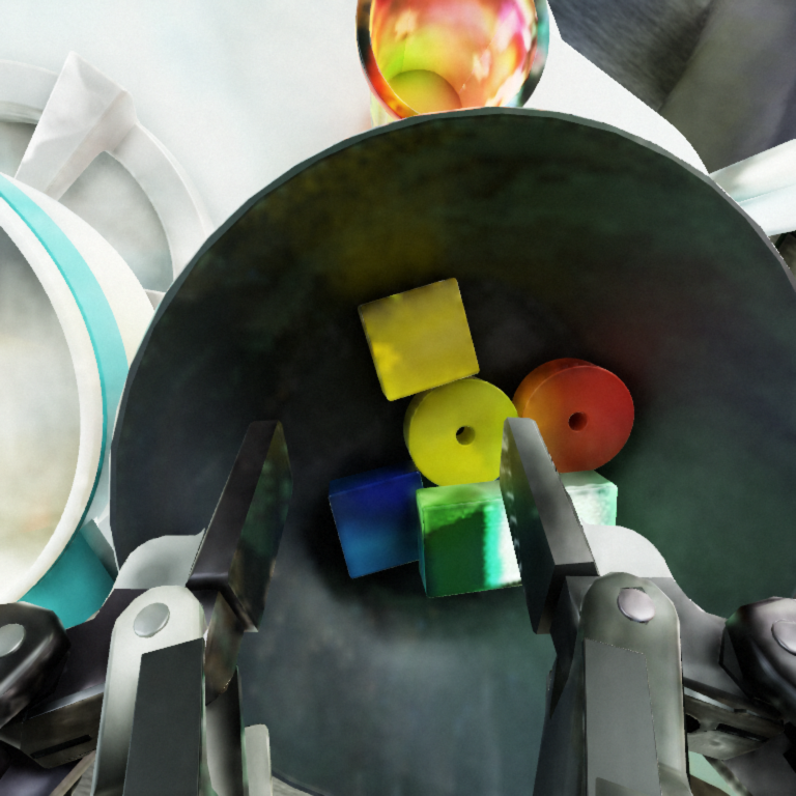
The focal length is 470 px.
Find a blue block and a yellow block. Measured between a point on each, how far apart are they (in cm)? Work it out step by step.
Blue block: at (389, 493), depth ≈ 14.8 cm
Yellow block: at (427, 356), depth ≈ 14.1 cm
Gap in the image plane ≈ 4.5 cm
Depth gap = 14.8 − 14.1 = 0.7 cm
Distance = √(gap in the image plane² + depth gap²) = √(4.5² + 0.7²) = 4.6 cm
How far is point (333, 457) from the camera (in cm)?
15.9
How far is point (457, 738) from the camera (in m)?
0.140
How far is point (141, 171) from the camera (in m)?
0.159
